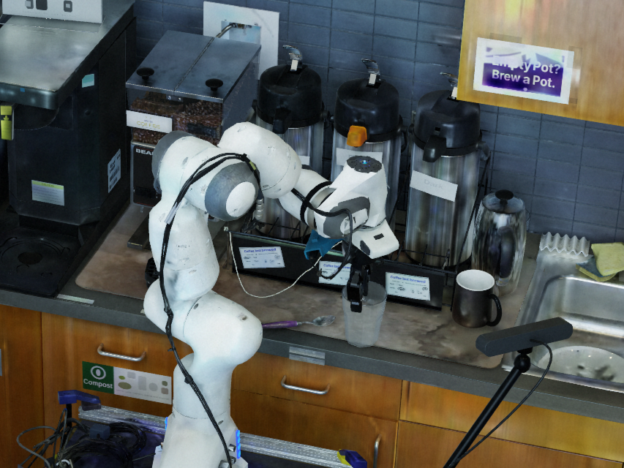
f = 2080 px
Where along the depth axis is the spot at column 592, row 352, counting from the camera? Tell me briefly.
The depth is 4.5 m.
Tell me the distance from the viewpoint to the spot at column 232, row 436. Tell me briefly.
Estimated at 4.0 m.
What depth does the camera see the spot at column 393, row 118 at? Tell me briefly.
About 4.5 m.
